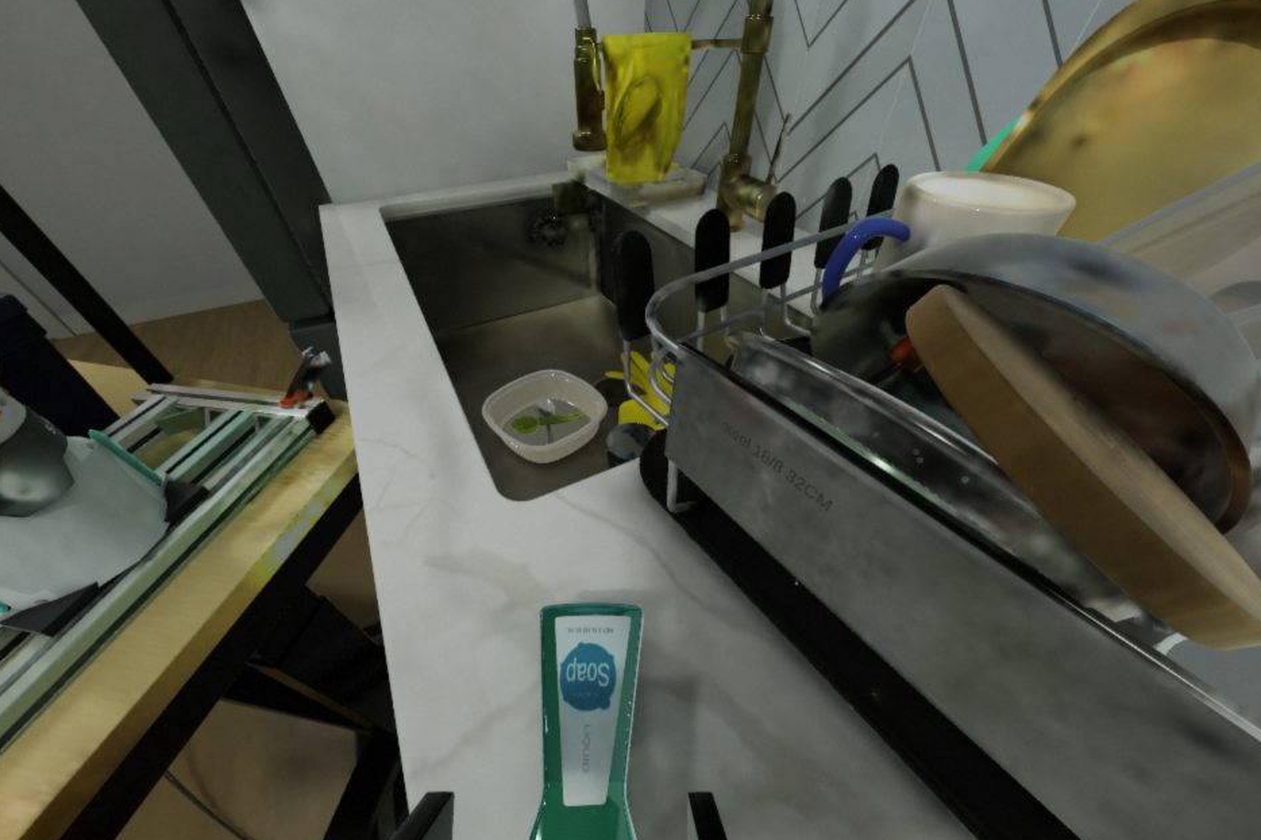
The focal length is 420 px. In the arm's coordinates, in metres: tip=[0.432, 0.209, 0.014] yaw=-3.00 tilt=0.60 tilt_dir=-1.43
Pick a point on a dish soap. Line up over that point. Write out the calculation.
Dish soap: at (590, 794)
Where the gripper would land: (580, 830)
Error right in the image ~ 0.004 m
Error up in the image ~ 0.011 m
Image right, in the arm's axes = (cos(yaw), sin(yaw)) = (cos(-3.00), sin(-3.00)) = (-0.990, -0.141)
Image up, in the arm's axes = (-sin(yaw), cos(yaw)) = (0.141, -0.990)
Move = error right * image right + error up * image up = 0.004 * (-0.990, -0.141) + 0.011 * (0.141, -0.990) = (-0.002, -0.011) m
New position = tip + move = (0.432, 0.209) + (-0.002, -0.011) = (0.430, 0.198) m
Length of the move = sqrt((-0.002)**2 + (-0.011)**2) = 0.011 m
Already lined up (within 0.02 m)? 0.011 < 0.02, so yes
